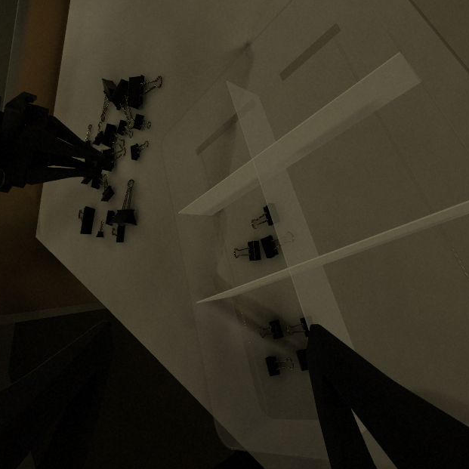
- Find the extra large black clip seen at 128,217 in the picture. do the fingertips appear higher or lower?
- The fingertips are lower in the picture.
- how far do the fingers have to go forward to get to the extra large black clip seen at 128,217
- Roughly 39.2cm.
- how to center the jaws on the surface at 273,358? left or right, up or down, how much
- 5.5cm right and 15.4cm down.
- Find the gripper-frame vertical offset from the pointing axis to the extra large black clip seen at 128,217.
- The gripper should go 12.8cm down.
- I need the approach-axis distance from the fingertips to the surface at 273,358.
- Close to 13.2cm.
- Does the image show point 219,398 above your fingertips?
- No.
